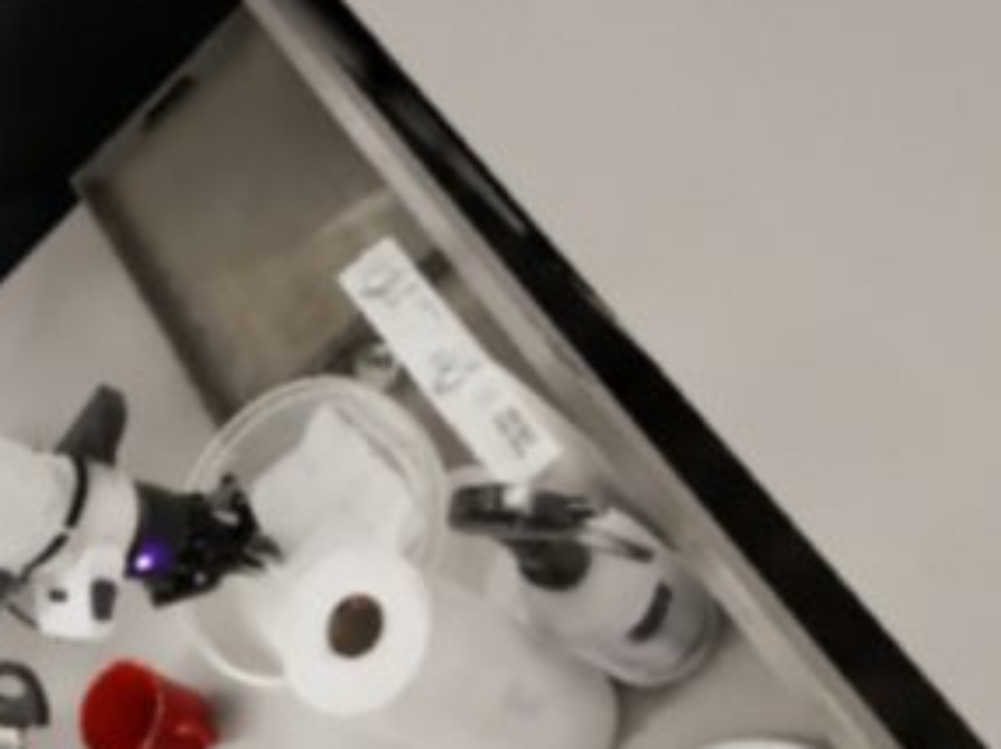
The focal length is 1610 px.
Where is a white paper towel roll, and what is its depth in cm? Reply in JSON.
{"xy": [425, 649], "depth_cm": 96.4}
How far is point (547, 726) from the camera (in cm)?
110.0
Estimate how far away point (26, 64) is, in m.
1.646
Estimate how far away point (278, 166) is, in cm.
155.6
